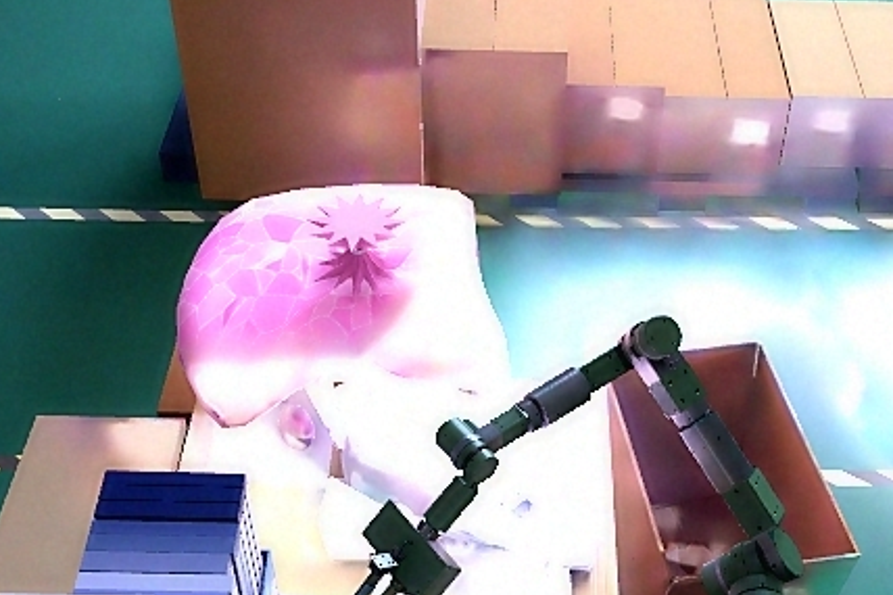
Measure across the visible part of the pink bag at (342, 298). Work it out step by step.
Actual span ≈ 55.6 cm
Edges: (177, 321), (481, 279)
Span in pixels = √((481 - 177)² + (321 - 279)²) = 307 px
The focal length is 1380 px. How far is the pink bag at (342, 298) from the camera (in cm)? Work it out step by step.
Distance from the camera = focal length · actual span / span in pixels = 1380 · 55.6 / 307 = 249.9 cm
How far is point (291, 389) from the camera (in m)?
2.457
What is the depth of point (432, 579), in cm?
199.9
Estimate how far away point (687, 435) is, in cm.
213.1
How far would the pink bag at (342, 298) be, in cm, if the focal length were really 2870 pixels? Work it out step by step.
Distance from the camera = focal length · actual span / span in pixels = 2870 · 55.6 / 307 = 519.8 cm
